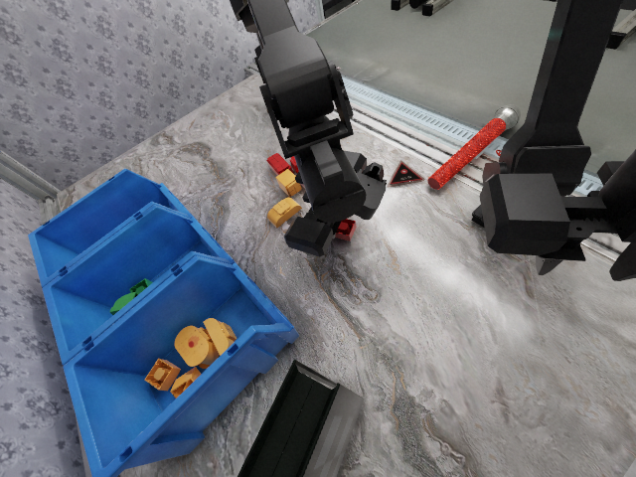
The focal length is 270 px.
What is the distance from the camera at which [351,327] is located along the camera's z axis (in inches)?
15.83

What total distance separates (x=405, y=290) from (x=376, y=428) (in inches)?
7.25

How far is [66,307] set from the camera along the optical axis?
400mm

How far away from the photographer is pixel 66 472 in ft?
1.181

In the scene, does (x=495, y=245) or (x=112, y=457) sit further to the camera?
(x=112, y=457)

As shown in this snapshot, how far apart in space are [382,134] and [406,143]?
7.0 centimetres

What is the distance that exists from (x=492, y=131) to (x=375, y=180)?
0.972ft

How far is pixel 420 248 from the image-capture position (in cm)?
44.5

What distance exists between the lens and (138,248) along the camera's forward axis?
468mm

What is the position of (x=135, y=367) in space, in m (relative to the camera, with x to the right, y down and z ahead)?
(-0.267, 0.189, 0.400)

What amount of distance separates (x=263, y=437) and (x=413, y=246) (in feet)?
1.130

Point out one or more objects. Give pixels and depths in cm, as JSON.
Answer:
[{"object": "yellow toy brick", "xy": [281, 210], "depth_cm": 52.0}, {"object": "orange square toy brick", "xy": [159, 379], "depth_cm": 39.2}, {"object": "long black channel", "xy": [304, 433], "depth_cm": 19.8}, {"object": "red cylinder", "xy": [505, 120], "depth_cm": 50.6}]

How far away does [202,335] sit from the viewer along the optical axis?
40.4 centimetres

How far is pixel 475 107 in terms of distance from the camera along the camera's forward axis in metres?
0.591

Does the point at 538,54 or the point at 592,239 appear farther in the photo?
the point at 538,54

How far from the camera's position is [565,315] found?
35.4 centimetres

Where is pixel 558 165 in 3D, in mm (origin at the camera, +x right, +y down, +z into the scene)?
(264, -80, 299)

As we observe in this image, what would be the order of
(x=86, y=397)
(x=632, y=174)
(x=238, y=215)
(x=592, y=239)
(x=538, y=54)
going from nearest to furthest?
(x=632, y=174) < (x=86, y=397) < (x=592, y=239) < (x=238, y=215) < (x=538, y=54)
